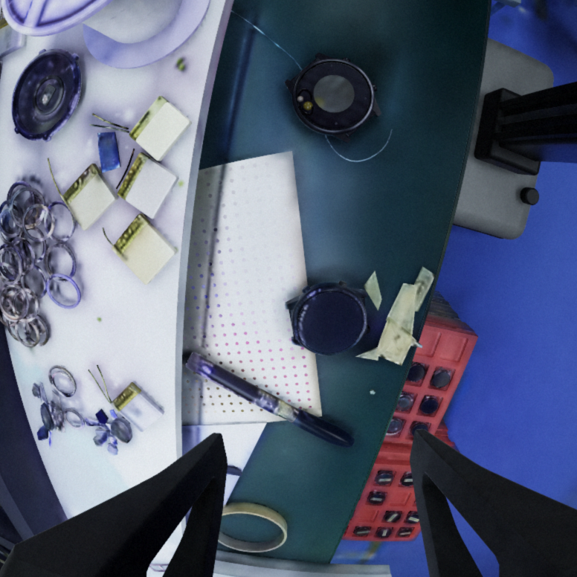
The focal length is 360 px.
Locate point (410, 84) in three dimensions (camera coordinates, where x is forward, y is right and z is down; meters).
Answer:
(0.193, 0.073, -0.128)

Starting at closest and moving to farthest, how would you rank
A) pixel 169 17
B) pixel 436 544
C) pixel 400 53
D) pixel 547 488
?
1. pixel 436 544
2. pixel 169 17
3. pixel 400 53
4. pixel 547 488

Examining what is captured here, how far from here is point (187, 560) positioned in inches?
3.05

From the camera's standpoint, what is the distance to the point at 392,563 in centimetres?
145.0

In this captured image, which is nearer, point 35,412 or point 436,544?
point 436,544

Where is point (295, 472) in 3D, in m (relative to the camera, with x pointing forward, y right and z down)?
(0.293, 0.005, 0.162)

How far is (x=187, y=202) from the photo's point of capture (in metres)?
0.15

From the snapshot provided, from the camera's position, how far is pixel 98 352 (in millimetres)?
178

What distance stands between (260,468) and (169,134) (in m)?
0.27

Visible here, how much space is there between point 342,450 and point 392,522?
0.80 meters

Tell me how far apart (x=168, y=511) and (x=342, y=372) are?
205mm

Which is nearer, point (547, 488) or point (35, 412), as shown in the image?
point (35, 412)

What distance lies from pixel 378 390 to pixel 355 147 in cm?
17.4

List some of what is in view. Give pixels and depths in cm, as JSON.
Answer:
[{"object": "black pen", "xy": [297, 414], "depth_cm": 25.6}, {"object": "white spool", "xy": [155, 8], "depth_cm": 10.6}]

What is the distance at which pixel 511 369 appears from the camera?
1054 millimetres

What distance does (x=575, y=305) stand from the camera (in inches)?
37.95

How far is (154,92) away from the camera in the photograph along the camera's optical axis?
0.446 feet

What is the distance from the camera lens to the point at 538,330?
100.3 centimetres
